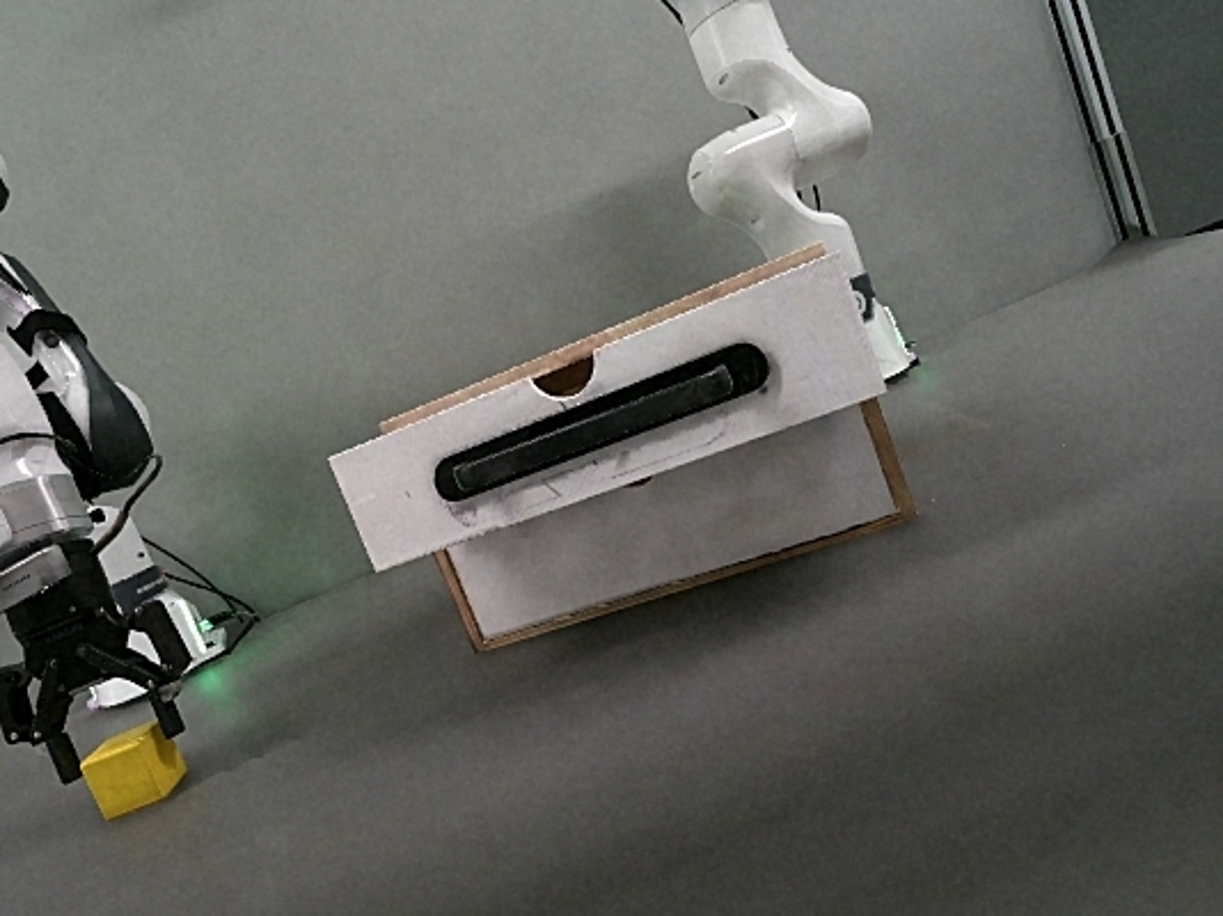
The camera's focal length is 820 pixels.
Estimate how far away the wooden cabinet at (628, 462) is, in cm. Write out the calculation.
Physical size ≈ 20.2 cm
Endpoints: (578, 341), (681, 590)
Size in the image = sqrt((681 - 578)^2 + (590 - 341)^2) = 269 px
Depth = focal length * physical size / size in the image = 820 * 20.2 / 269 = 61.6 cm
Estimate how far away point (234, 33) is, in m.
1.241
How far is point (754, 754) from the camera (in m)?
0.365
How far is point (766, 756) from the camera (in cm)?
36.0
